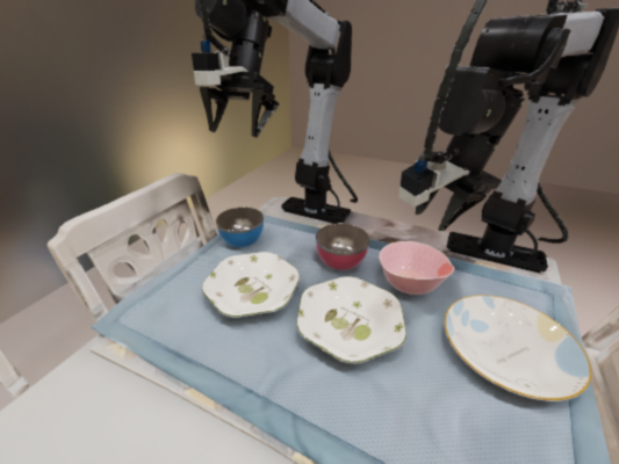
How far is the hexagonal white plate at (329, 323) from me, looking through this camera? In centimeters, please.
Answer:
58.2 centimetres
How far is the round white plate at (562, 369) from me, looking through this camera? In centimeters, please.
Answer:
50.6 centimetres
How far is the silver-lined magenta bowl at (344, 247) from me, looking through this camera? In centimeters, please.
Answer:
77.0 centimetres
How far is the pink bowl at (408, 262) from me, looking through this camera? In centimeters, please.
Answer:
70.9 centimetres
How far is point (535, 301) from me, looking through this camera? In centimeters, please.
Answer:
64.4 centimetres
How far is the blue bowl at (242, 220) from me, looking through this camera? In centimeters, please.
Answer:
84.3 centimetres
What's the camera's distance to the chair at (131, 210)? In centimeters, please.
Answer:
67.2 centimetres
